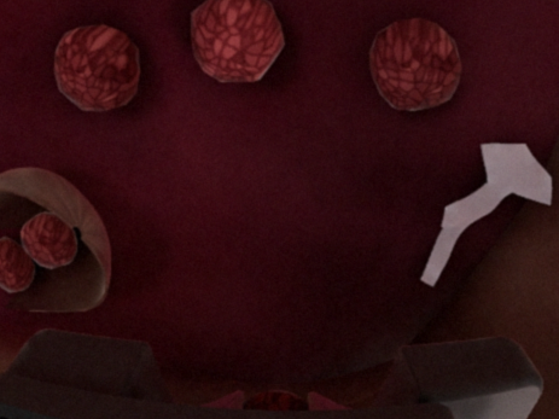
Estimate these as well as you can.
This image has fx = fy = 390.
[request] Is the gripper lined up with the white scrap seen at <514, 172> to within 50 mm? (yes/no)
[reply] no
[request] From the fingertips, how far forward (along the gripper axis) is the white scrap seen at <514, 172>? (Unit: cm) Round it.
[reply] Close to 2 cm.
